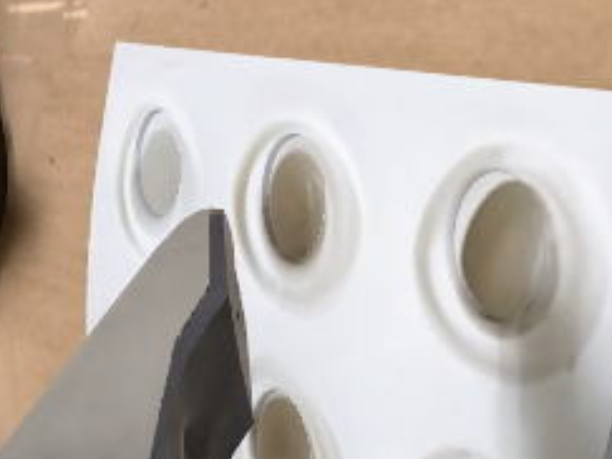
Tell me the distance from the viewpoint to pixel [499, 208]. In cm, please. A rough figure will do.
19cm
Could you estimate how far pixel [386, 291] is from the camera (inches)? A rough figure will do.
8in
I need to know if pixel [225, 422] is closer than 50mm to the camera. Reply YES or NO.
NO
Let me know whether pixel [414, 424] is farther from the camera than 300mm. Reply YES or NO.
NO
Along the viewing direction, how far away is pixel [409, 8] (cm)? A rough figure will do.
27cm
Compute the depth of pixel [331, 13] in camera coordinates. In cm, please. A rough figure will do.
29cm
